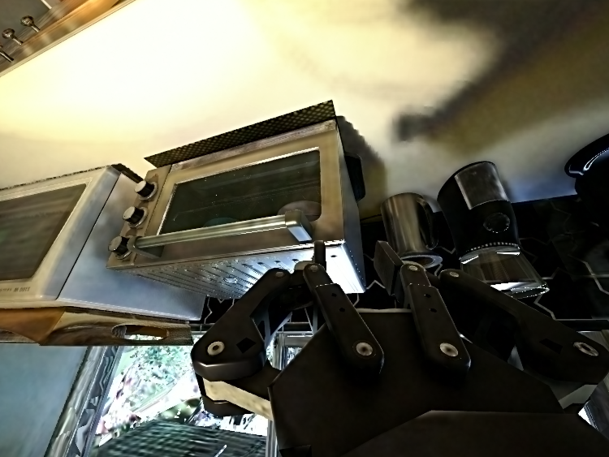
**Compared with the wooden tray at column 44, row 319, is the grey toaster oven at column 262, row 226 farther from the camera? Write 1 for yes and 0 for no.**
0

**How far apart, point to point, are the wooden tray at column 44, row 319 and point column 424, row 355?**
651 millimeters.

**Please determine how far apart the coffee grinder at column 483, row 247 and the metallic cylindrical container at column 405, row 235 are.**
155 millimeters.

**Please tell me whether point column 269, row 448 or point column 403, row 152 is farther from the camera.**
Point column 269, row 448.

**How far is the metallic cylindrical container at column 405, row 235 from me, looking through this camera?**
552 millimeters.

**Farther one, the coffee grinder at column 483, row 247 or point column 287, row 265?**
The coffee grinder at column 483, row 247.

**Assess if point column 70, row 144 is at a larger distance from the camera than point column 450, row 391. Write 1 for yes and 0 for no.**
1

